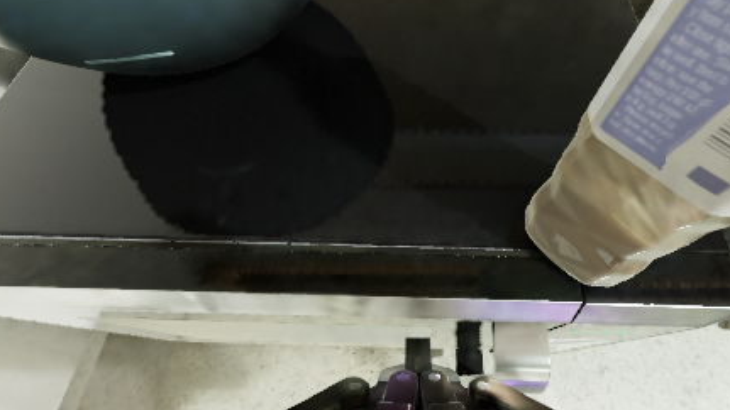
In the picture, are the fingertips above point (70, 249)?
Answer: No.
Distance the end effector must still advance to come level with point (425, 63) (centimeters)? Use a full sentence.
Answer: Projected onto the approach axis, the distance from the fingertips to point (425, 63) comes to 8.5cm.
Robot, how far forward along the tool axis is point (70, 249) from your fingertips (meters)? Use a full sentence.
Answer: Point (70, 249) lies ahead of the gripper tips, along the gripper axis, by 0.005m.
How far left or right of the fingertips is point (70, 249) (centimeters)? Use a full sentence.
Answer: The lateral move that lines the hand up with point (70, 249) is 19.1cm left.
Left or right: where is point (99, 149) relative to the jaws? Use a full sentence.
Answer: From the hand's current position, point (99, 149) is to the left.
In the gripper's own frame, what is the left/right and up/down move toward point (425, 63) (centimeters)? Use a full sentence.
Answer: Aligning the claw with point (425, 63) in gripper coordinates takes 0.7cm right and 18.7cm up.
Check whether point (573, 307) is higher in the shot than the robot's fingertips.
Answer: Yes.
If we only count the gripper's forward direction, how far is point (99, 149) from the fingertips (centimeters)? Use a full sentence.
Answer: Along the gripper's pointing direction, point (99, 149) lies ahead of the fingertips by 4.3cm.
